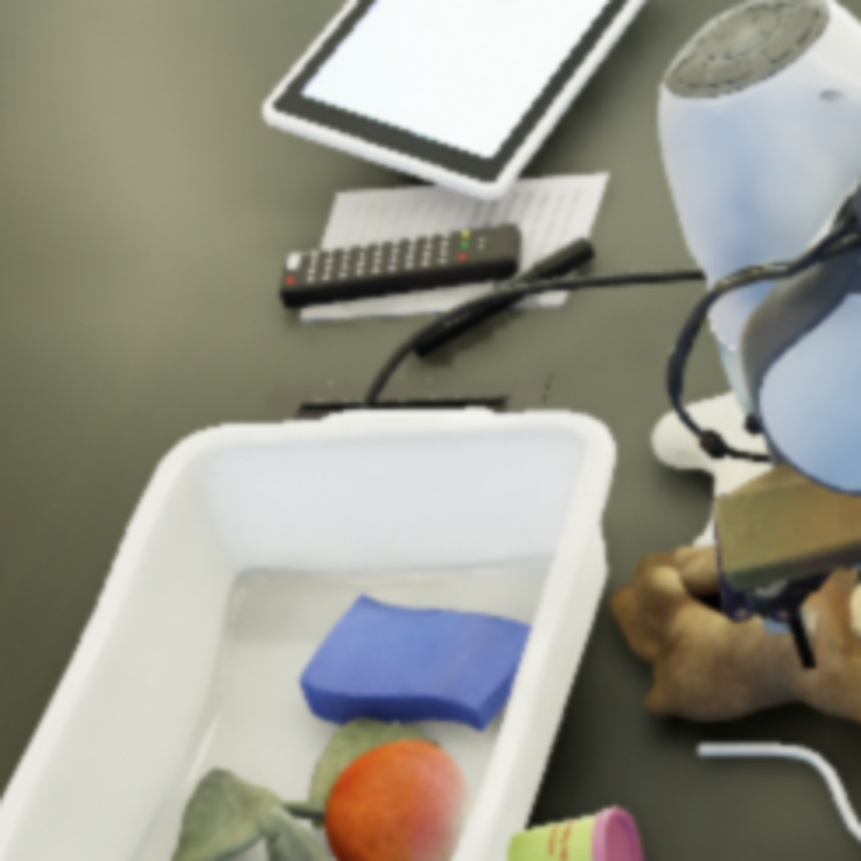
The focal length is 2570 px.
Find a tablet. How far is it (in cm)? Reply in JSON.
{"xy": [516, 1], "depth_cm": 178.1}
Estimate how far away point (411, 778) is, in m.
1.281
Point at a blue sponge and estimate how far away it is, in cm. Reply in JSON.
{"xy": [404, 659], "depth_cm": 140.6}
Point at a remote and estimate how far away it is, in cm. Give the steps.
Position in the image: (439, 267)
Edges: (280, 283), (521, 249)
Size in the image = √((521 - 280)² + (283 - 249)²) = 243 px
Real size ≈ 16.3 cm
Distance = focal length × real size / size in the image = 2570 × 16.3 / 243 = 172.4 cm
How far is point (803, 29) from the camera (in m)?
0.981
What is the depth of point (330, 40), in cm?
176.6
